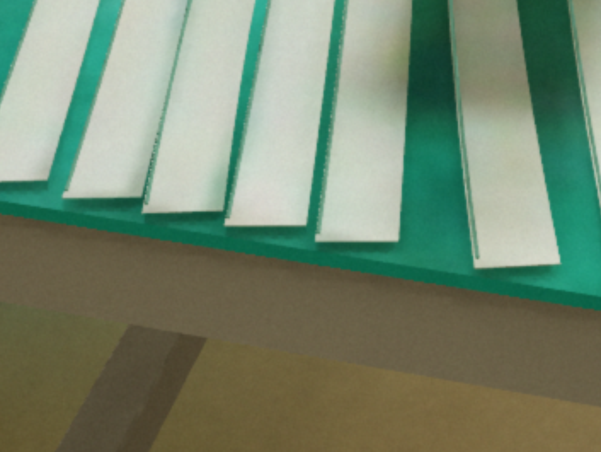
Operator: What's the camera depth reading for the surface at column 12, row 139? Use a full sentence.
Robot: The surface at column 12, row 139 is at a depth of 26.5 cm.
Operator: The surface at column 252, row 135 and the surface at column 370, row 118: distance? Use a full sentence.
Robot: The real-world distance between the surface at column 252, row 135 and the surface at column 370, row 118 is approximately 2.1 cm.
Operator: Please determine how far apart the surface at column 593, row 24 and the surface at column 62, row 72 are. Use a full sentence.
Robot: The direct distance between the surface at column 593, row 24 and the surface at column 62, row 72 works out to 10.1 cm.
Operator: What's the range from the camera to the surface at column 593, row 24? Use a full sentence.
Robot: The distance between the camera and the surface at column 593, row 24 comes out to 28.1 cm.
